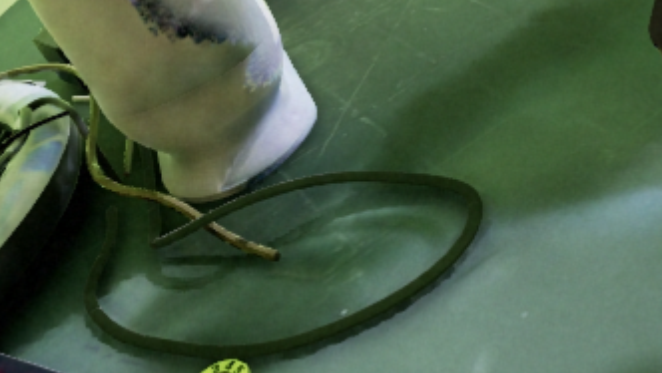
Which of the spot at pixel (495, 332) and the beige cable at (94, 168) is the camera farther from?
beige cable at (94, 168)
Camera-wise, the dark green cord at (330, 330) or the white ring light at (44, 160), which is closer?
dark green cord
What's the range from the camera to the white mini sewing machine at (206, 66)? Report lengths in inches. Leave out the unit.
13.8
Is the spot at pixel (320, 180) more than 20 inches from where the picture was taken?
No.
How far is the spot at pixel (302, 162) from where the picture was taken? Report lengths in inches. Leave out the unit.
14.9
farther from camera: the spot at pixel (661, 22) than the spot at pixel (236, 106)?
No.
